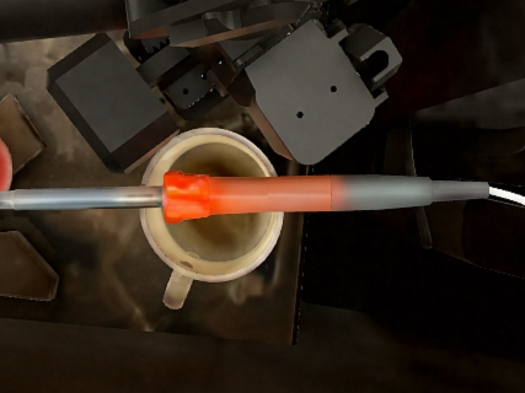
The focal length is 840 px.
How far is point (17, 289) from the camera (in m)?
0.494
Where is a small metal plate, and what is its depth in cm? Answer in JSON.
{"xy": [19, 133], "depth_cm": 50.7}
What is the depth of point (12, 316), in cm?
50.8
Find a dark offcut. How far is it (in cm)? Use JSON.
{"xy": [15, 275], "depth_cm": 49.5}
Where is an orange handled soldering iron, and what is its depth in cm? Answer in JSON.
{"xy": [196, 200], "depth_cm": 41.1}
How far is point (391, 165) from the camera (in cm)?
127.5
